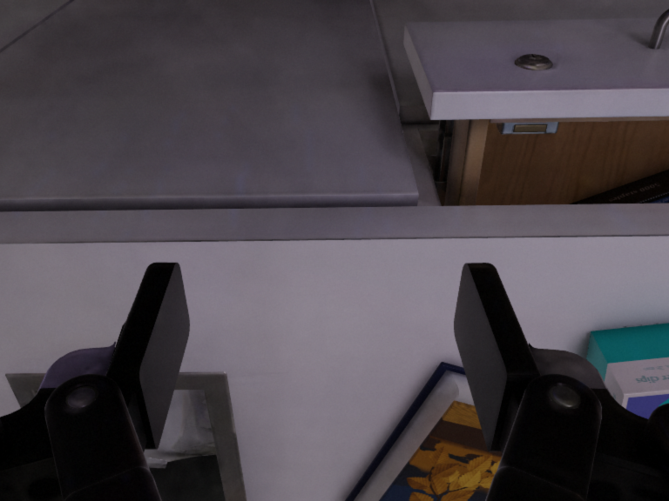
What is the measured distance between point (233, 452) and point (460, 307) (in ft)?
1.312

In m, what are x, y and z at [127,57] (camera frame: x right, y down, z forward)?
(-0.231, -0.215, 0.657)

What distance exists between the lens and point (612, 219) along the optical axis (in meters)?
0.385

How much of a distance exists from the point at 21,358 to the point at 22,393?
38mm

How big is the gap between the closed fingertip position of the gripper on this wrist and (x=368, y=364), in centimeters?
29.6

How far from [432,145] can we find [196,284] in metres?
0.273

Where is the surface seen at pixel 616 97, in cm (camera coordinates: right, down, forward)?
(17.4, -9.5, 37.2)

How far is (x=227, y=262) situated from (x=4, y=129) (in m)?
0.274

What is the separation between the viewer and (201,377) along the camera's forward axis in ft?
1.436

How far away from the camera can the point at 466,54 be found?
1.398ft

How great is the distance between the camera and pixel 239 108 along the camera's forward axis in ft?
1.758

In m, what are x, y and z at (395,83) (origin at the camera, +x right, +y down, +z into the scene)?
(0.061, -0.166, 0.588)

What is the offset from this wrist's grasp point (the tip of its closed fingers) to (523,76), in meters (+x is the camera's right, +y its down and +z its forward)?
(0.126, -0.120, 0.241)

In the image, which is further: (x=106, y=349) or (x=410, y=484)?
(x=410, y=484)

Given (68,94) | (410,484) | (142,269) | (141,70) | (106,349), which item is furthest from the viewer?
(141,70)

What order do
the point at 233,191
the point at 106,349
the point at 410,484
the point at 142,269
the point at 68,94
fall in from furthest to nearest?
the point at 68,94 → the point at 410,484 → the point at 233,191 → the point at 142,269 → the point at 106,349

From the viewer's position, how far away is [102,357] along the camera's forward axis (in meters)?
0.112

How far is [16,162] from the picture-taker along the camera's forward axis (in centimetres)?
45.3

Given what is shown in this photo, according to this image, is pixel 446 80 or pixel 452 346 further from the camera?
pixel 452 346

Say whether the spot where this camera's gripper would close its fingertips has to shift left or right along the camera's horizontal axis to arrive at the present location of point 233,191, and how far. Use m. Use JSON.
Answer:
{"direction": "left", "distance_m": 0.068}

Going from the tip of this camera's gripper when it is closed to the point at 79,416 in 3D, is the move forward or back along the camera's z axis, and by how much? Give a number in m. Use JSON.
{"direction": "back", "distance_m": 0.055}

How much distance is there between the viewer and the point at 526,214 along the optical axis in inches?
15.36

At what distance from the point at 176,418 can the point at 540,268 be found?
1.603ft

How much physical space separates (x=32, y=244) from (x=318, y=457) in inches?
11.10

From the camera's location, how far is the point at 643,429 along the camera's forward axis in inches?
3.97

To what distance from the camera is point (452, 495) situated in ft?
1.500
